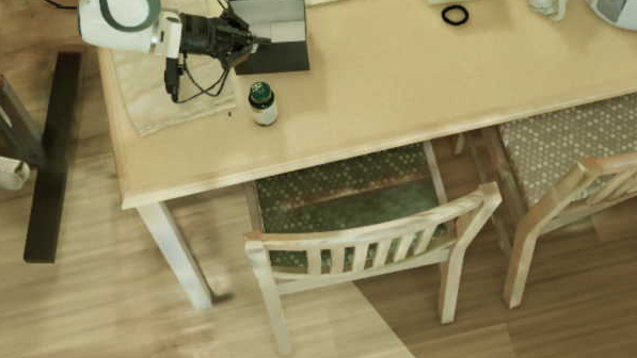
How much further away from here is the spot at pixel (x=631, y=337) than the spot at pixel (x=362, y=241)? Approx. 0.77 m
How far into the scene is the medicine bottle at (x=267, y=113), counting from the camera? Approx. 1.81 m
Report the depth difference of the spot at pixel (x=100, y=116) with respect to the chair at (x=408, y=208). Approx. 0.64 m
From where this photo was taken, how far away is the spot at pixel (x=300, y=223)? Approx. 2.12 m
Check whether the distance from the camera to the spot at pixel (x=122, y=86) is below 1 m. No
between the spot at pixel (x=56, y=281) and the spot at pixel (x=327, y=23) which is further from camera The spot at pixel (x=56, y=281)
how far the chair at (x=408, y=208) from the medicine bottle at (x=267, y=113) Approx. 0.48 m
Calculate the distance from the spot at pixel (x=300, y=223) to the spot at pixel (x=122, y=86). Approx. 0.51 m
